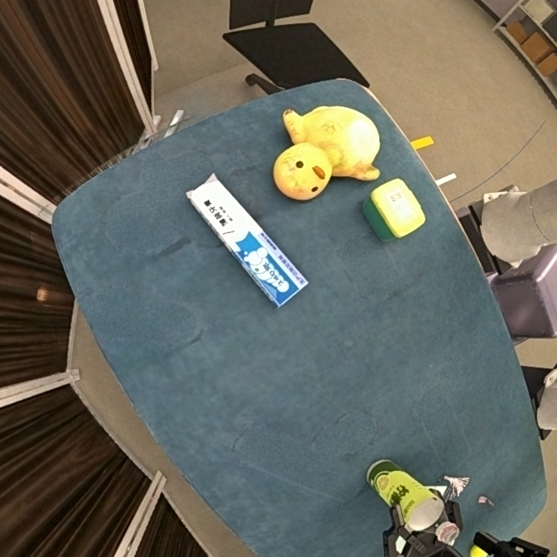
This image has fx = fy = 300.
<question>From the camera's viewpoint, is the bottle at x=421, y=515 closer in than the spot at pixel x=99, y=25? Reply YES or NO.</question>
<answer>YES</answer>
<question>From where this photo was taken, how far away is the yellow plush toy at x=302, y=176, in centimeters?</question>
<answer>~43.6 centimetres</answer>
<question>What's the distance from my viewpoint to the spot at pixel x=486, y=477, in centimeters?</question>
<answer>~47.7 centimetres</answer>
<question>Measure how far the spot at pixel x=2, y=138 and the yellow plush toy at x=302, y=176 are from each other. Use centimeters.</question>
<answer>~71.2 centimetres</answer>
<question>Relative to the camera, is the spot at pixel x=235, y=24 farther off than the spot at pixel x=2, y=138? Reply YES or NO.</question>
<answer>YES</answer>
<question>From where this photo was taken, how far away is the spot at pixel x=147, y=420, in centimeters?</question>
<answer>~42.0 centimetres</answer>
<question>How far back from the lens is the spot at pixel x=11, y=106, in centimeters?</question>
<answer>~42.4 centimetres</answer>
